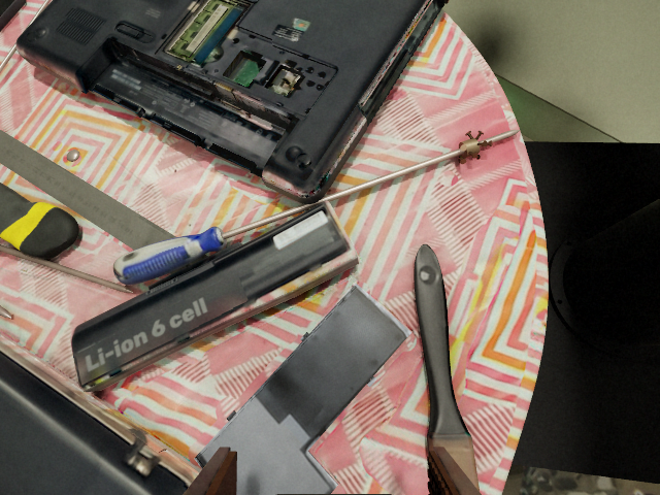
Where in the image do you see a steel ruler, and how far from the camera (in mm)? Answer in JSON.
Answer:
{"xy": [128, 224], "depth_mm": 293}

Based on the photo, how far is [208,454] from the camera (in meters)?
0.234

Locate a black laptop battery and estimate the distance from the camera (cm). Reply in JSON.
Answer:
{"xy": [131, 334], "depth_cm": 24.3}

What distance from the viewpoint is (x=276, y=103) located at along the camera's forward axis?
0.275m

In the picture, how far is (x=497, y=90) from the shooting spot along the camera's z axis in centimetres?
29.0

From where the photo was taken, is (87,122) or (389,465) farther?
(87,122)

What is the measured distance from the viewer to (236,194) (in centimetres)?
29.1

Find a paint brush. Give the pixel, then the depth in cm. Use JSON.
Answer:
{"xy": [443, 415], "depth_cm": 21.7}

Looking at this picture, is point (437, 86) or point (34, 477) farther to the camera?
point (437, 86)

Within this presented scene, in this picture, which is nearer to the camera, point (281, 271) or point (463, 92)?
point (281, 271)

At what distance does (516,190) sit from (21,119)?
17.62 inches

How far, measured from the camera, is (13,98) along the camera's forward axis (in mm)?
354

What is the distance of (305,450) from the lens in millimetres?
228

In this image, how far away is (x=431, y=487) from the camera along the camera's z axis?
0.138 m

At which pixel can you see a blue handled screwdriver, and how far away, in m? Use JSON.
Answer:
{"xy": [215, 239], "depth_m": 0.259}

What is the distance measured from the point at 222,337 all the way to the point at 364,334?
102 mm

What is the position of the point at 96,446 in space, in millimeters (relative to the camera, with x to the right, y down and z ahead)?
(-142, 120, 218)

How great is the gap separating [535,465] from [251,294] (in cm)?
46.3

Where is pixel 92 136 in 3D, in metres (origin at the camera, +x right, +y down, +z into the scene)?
(-0.217, -0.101, 0.328)

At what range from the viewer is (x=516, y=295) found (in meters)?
0.242
